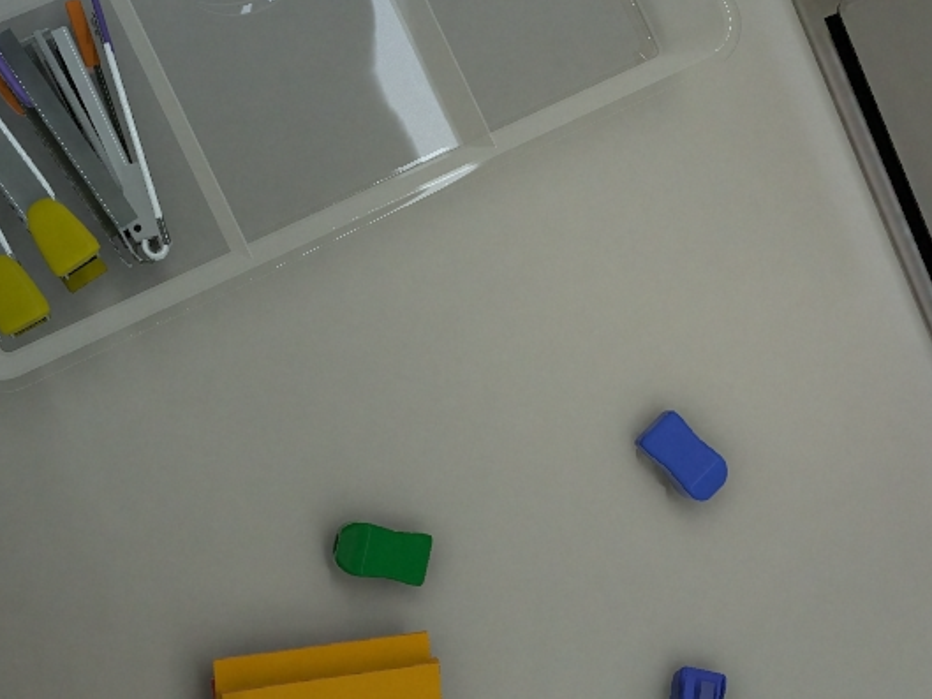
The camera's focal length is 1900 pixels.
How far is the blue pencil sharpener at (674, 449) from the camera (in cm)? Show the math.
Actual size ≈ 3.6 cm
Edge pixels: (650, 425), (716, 491)
Size in pixels = √((716 − 650)² + (491 − 425)²) = 93 px
Depth = focal length × actual size / size in pixels = 1900 × 3.6 / 93 = 73.5 cm
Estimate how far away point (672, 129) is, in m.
0.759
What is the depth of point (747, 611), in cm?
74.6
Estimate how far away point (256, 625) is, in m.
0.692
